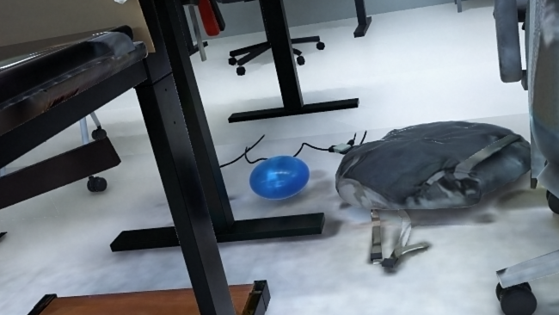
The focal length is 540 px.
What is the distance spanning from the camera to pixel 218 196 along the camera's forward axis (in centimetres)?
139.4

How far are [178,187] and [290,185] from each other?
0.749m

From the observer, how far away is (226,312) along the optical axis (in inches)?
36.67

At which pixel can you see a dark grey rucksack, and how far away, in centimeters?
(400,177), 133.3 centimeters

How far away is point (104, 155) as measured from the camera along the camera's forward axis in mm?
741

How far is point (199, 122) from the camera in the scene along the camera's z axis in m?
1.321

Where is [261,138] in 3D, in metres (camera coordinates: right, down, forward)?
(-0.064, -0.075, 2.134)

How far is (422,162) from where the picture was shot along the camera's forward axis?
1.348 metres

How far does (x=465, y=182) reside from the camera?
126.5cm

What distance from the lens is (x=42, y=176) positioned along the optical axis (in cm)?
76.2

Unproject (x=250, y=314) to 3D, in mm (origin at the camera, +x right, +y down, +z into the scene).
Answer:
(-52, 297, 1066)

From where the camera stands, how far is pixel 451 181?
128.1 cm

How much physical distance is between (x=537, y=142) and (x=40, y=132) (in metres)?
0.487

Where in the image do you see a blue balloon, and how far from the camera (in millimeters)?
(285, 178), 1534 millimeters
